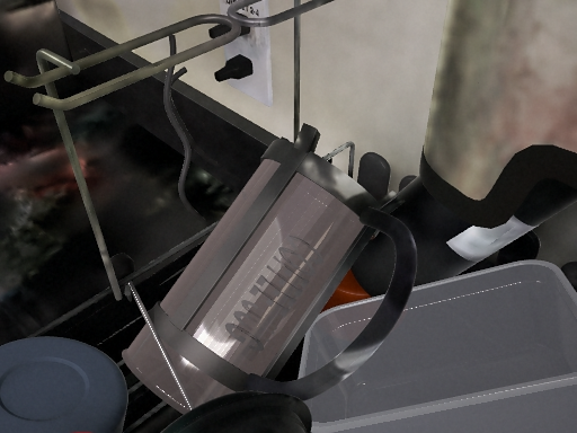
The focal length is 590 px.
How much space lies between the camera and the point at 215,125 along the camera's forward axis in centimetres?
68.8

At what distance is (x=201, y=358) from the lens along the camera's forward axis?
0.36 meters

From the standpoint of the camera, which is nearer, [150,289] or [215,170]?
[150,289]

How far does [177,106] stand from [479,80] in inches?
23.48

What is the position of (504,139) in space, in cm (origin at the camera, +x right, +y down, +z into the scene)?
(6.7, -2.4, 18.3)

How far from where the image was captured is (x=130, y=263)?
41.0 cm

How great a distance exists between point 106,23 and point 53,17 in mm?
86

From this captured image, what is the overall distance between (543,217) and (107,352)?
0.31 m

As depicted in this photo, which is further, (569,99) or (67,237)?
(67,237)

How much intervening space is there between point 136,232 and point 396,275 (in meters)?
0.41

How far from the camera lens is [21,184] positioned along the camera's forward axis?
2.464 ft

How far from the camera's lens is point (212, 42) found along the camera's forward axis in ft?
0.88

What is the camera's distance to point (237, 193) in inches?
28.73

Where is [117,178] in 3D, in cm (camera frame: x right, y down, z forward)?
(-22.0, -4.9, 75.6)

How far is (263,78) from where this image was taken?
0.60 m

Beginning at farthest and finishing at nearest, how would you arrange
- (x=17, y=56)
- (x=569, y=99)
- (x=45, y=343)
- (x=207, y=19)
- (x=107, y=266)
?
(x=17, y=56) > (x=107, y=266) > (x=45, y=343) > (x=207, y=19) > (x=569, y=99)

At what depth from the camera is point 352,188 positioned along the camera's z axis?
0.38 meters
